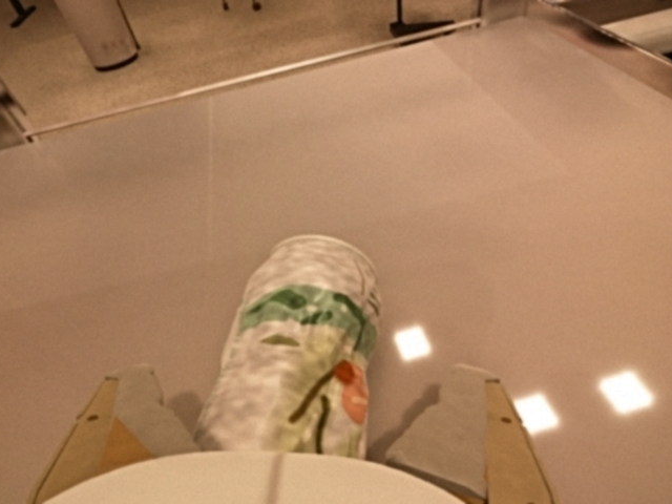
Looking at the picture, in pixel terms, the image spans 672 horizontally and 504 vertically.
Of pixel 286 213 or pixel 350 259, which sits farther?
pixel 286 213

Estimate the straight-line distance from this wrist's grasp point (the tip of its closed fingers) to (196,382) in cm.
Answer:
7.7

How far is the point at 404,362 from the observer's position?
0.204 meters

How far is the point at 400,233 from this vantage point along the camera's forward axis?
26.4cm

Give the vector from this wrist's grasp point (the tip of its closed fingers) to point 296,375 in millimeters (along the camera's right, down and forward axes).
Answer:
(-1, -4, -19)

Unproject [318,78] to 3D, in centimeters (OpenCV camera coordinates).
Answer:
(-1.8, -17.6, 43.1)

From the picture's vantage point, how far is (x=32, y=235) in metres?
0.315

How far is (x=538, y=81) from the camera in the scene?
36.5cm

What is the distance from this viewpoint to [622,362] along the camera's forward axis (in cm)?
19.2

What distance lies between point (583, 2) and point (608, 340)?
3.410 ft

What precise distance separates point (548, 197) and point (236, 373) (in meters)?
0.217

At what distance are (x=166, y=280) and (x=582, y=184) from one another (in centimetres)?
26.6

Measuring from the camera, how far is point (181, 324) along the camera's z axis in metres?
0.237

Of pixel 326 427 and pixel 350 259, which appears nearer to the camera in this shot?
pixel 326 427

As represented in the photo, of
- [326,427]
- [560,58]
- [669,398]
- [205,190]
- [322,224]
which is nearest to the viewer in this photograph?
[326,427]

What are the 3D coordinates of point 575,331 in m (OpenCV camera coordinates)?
(0.111, 0.037, 0.205)

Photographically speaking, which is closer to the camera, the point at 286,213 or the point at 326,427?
the point at 326,427

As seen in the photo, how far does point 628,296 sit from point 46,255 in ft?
1.182

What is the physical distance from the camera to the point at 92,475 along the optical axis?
82 millimetres

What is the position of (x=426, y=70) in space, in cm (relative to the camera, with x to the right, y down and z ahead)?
(8.5, -17.1, 40.7)

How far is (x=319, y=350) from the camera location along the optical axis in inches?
6.11

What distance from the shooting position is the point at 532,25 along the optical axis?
441mm

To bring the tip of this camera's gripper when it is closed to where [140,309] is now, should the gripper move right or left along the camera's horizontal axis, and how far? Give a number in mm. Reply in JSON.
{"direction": "left", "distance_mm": 105}

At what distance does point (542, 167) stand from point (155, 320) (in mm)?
263

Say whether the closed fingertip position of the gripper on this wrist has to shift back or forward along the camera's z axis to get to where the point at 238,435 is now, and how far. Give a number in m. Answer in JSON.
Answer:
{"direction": "back", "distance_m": 0.036}

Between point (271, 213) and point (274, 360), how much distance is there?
163 mm

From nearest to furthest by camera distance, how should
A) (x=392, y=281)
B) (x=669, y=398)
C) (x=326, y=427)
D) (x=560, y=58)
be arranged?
(x=326, y=427), (x=669, y=398), (x=392, y=281), (x=560, y=58)
